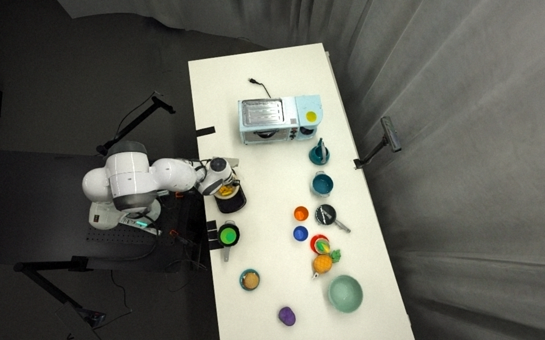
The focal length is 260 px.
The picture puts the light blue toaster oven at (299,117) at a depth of 139 cm.
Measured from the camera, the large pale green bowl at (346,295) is 132 cm away.
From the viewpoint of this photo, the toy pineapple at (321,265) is 129 cm away.
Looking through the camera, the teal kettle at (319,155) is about 155 cm away.
